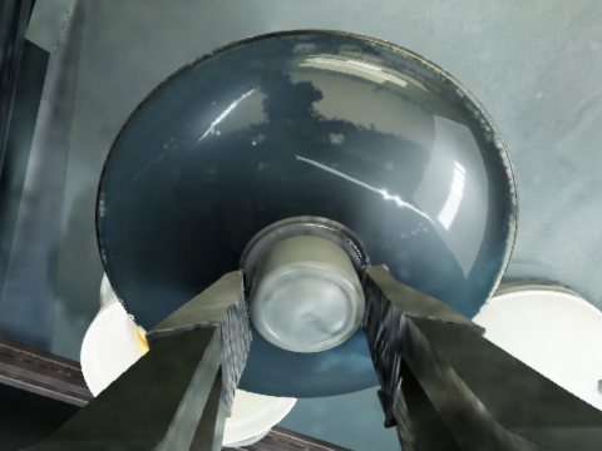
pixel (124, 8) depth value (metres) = 0.182
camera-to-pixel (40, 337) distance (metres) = 0.275
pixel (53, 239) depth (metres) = 0.239
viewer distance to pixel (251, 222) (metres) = 0.100
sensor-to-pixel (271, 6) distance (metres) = 0.185
